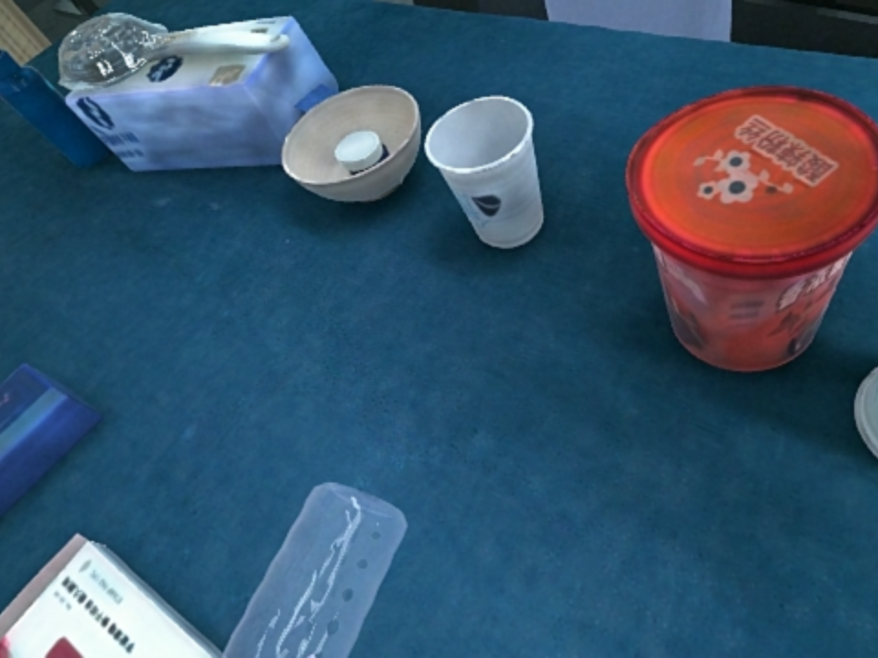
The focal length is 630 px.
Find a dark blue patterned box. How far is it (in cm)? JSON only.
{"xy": [10, 421], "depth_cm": 42.1}
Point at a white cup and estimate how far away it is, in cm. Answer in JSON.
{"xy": [507, 205], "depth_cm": 42.6}
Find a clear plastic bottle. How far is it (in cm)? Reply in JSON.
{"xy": [333, 562], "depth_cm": 30.5}
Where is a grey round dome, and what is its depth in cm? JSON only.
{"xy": [107, 42], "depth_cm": 54.2}
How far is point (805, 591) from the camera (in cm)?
29.9
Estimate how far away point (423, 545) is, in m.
0.354
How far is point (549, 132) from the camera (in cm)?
53.2
